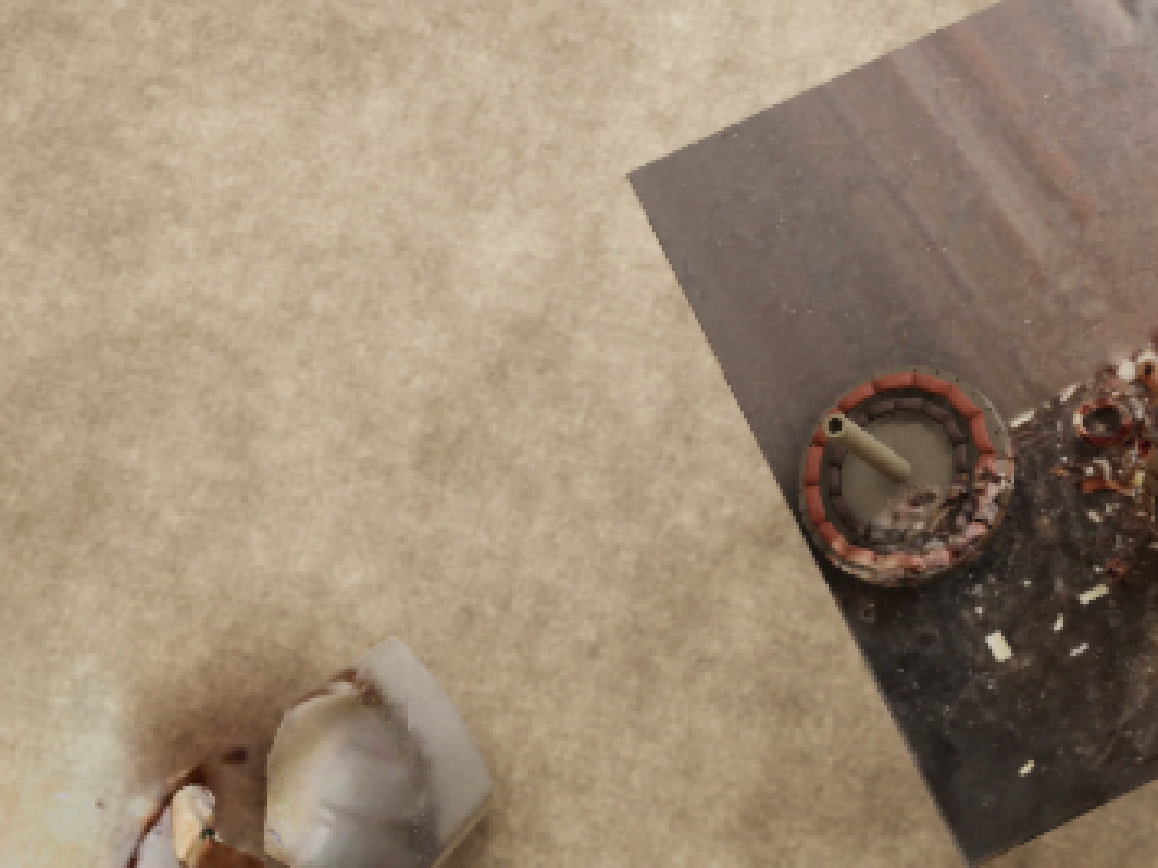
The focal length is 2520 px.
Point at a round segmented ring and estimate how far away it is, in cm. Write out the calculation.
Pixel: (918, 507)
Opposite edges: (906, 365), (906, 586)
Apparent span = 586 - 365 = 221 px
Actual span: about 15.5 cm
Depth = focal length * actual span / apparent span = 2520 * 15.5 / 221 = 176.7 cm
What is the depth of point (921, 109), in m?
1.879
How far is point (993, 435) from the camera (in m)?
1.710
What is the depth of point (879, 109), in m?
1.881
